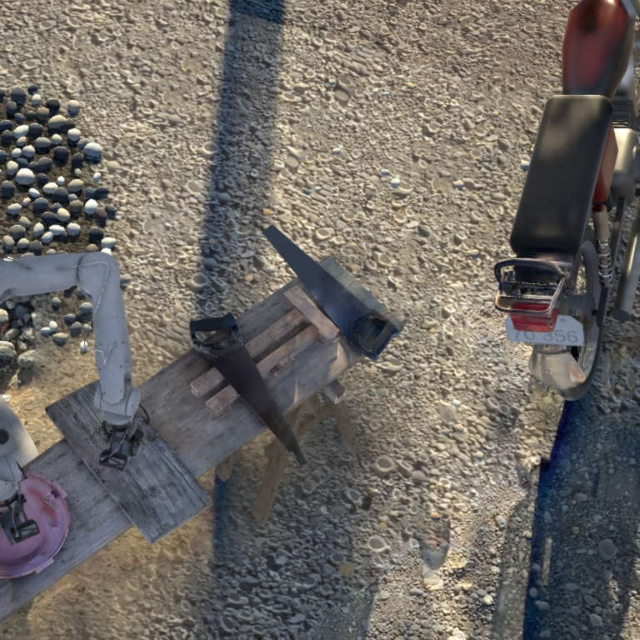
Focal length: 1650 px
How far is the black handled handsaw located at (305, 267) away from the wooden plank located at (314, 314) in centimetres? 18 centimetres
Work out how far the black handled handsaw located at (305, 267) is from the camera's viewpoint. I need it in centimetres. 475 centimetres
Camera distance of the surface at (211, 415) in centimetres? 448 centimetres
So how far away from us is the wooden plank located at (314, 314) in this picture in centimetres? 463 centimetres
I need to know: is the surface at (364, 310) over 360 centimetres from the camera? Yes
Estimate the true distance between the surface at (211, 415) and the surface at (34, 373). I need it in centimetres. 112 centimetres
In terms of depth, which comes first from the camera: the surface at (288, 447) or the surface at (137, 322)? The surface at (288, 447)
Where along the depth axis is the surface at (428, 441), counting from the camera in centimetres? 533 centimetres
